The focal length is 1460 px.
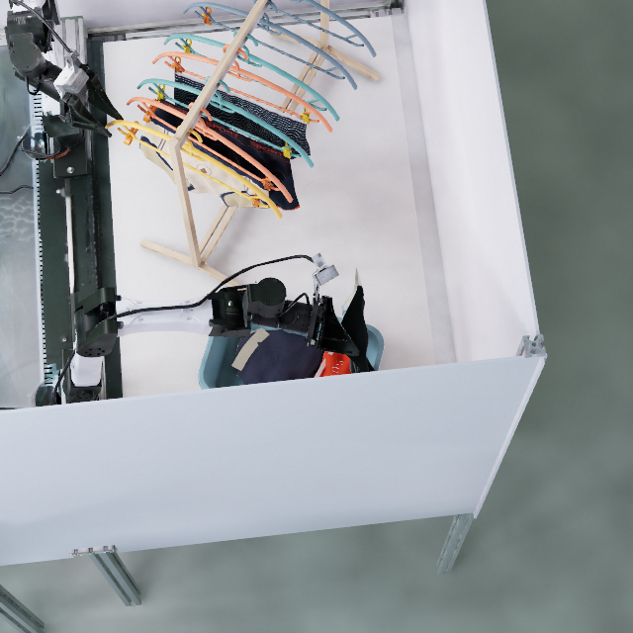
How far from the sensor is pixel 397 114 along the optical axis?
10.819ft

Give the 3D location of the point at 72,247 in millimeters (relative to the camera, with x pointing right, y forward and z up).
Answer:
(-531, 3178, 150)

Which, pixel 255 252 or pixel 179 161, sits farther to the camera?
pixel 255 252

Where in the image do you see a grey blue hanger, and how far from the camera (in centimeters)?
(335,63), 281.6 centimeters

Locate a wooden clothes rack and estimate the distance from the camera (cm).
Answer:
(183, 192), 277.3 cm

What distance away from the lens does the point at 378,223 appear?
10.504 ft

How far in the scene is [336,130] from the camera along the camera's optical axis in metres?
3.283

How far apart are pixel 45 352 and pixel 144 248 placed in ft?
1.028

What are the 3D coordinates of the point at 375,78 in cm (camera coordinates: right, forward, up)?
(13.4, 331.3, 54.0)

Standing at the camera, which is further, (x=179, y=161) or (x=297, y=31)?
(x=297, y=31)

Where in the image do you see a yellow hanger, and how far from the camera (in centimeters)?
(189, 144), 269.1 centimeters

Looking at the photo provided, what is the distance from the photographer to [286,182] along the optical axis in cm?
290.5

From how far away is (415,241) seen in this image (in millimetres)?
3185

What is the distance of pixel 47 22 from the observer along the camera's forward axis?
9.001 feet

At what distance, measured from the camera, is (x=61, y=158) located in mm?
3243

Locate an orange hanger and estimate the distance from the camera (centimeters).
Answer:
(266, 83), 276.4 centimeters

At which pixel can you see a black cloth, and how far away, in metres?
(360,335), 2.737 metres

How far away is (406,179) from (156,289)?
1.984 feet

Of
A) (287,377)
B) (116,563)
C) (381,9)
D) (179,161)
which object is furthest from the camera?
(381,9)

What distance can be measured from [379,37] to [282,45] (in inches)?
8.84

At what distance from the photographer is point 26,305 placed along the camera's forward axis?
3131 millimetres

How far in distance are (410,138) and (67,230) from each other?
0.789 meters
